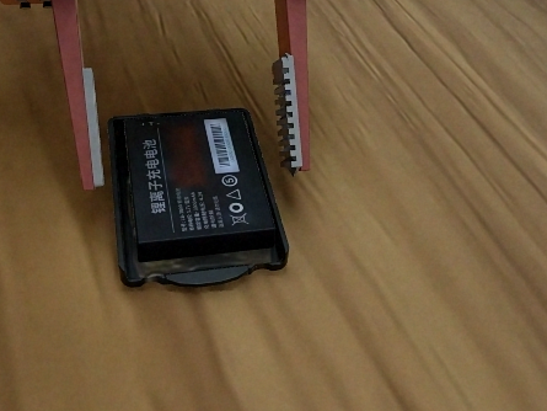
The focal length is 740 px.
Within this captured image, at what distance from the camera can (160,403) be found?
0.739 feet

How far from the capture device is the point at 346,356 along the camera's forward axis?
0.24 metres

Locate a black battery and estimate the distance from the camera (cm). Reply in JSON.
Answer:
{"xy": [191, 207], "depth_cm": 26.6}

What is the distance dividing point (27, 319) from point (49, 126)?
0.10 m

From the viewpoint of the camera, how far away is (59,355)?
23.5cm

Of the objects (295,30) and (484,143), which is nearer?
(295,30)

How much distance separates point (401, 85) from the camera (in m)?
0.35

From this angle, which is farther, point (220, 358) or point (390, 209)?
point (390, 209)

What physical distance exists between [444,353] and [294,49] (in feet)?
0.39

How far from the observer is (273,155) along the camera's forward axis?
310 mm

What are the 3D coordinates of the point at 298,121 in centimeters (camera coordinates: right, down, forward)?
(0.9, -3.1, 26.8)

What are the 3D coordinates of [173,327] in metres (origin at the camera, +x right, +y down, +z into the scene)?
(-0.033, 0.040, 0.245)

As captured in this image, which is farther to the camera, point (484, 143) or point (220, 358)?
point (484, 143)

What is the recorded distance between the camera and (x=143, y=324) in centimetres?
24.5

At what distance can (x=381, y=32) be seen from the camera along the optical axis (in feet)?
1.27

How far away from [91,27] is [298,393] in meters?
0.23

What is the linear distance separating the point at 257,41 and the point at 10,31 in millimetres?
121

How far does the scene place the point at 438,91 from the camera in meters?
0.35
